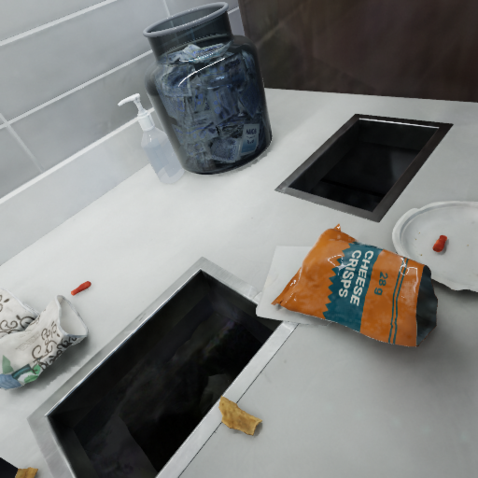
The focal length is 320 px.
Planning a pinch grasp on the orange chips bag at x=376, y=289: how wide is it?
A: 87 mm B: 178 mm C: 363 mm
A: 87 mm
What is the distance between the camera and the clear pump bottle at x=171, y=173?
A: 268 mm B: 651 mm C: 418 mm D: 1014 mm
B: 651 mm
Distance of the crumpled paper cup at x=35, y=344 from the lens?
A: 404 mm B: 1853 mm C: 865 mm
A: 404 mm
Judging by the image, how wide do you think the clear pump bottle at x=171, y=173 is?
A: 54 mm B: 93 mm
A: 54 mm
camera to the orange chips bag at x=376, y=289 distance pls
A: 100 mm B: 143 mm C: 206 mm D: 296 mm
D: 296 mm
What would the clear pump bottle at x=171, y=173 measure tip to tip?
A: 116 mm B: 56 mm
A: 116 mm
